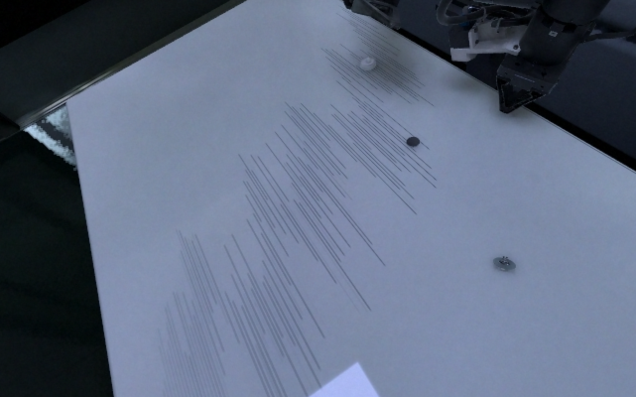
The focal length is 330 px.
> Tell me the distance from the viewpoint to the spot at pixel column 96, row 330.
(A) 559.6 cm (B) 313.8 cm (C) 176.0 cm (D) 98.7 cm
D
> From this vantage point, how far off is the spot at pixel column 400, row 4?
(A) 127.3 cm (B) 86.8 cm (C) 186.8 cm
A
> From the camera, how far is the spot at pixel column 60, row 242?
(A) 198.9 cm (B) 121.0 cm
B
